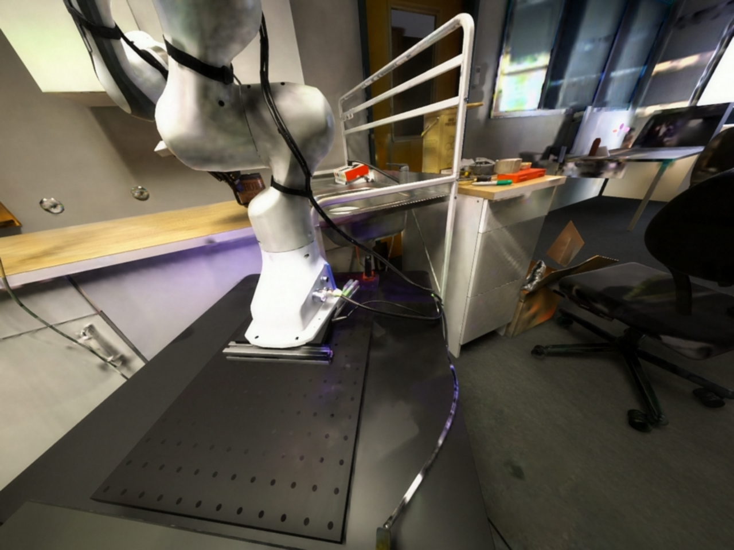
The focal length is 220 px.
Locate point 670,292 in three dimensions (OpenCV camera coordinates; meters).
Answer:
(1.263, 0.073, 0.898)

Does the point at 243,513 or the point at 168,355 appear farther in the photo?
the point at 168,355

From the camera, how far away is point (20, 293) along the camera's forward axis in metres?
0.529

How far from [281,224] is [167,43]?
0.232 meters

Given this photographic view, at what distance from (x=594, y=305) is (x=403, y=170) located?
1.020m

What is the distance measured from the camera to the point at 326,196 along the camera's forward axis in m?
1.072

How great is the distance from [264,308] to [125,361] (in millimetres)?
699

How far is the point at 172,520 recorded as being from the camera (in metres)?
0.240

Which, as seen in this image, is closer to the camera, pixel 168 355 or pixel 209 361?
pixel 209 361

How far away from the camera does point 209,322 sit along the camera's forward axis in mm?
536

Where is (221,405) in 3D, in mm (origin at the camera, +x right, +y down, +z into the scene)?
(-226, 203, 336)

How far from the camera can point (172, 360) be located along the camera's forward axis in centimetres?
44.1

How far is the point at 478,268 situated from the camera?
3.083ft

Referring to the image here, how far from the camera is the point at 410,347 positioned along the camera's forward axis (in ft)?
1.357

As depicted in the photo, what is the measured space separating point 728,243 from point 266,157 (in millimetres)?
1220

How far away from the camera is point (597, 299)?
3.048ft

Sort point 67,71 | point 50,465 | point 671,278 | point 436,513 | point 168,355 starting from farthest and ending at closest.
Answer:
1. point 671,278
2. point 67,71
3. point 168,355
4. point 50,465
5. point 436,513
